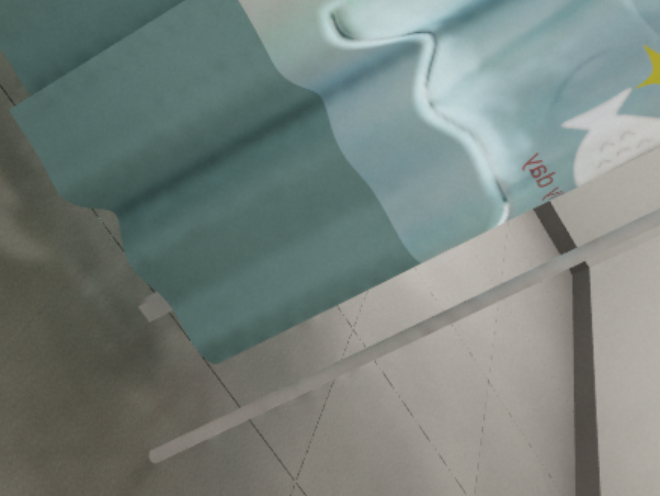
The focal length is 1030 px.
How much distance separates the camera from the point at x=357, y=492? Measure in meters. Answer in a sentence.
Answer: It's 2.27 meters away.
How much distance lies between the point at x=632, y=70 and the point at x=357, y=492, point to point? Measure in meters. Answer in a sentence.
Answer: That's roughly 1.22 meters.
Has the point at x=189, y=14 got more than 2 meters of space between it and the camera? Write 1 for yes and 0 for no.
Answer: 0
